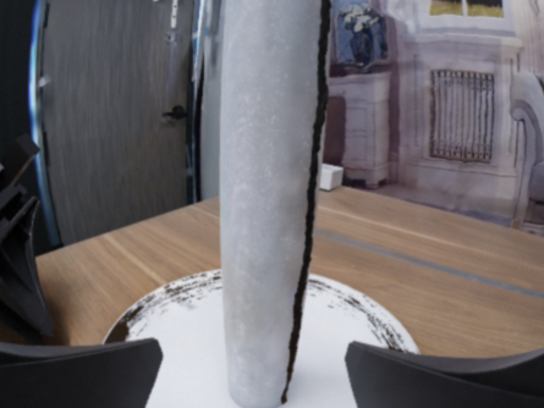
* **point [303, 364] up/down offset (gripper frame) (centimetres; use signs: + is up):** -11.1
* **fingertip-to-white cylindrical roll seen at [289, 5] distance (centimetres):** 13.0
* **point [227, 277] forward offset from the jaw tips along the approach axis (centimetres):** 3.8
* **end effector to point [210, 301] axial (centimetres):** 14.9
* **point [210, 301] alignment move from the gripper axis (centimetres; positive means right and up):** [-5.2, -10.8]
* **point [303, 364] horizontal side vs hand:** right
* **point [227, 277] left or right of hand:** left
